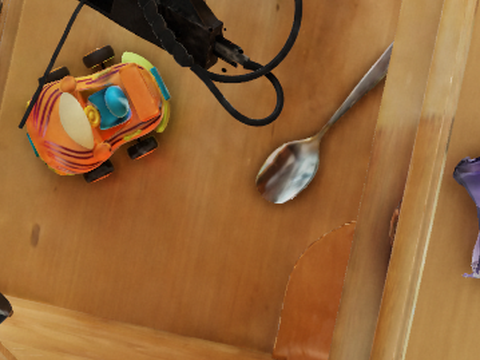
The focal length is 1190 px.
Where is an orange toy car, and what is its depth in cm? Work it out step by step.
Pixel: (94, 107)
Edges: (32, 147), (163, 81)
Span in the image = √((163 − 32)² + (147 − 81)²) = 147 px
True span ≈ 12.2 cm
Distance = focal length × true span ÷ span in the image = 1190 × 12.2 ÷ 147 = 98.8 cm
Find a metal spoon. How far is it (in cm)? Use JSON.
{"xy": [273, 177], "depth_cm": 102.3}
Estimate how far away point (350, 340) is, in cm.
65.7
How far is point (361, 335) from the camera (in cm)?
65.5
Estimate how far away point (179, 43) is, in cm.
79.2
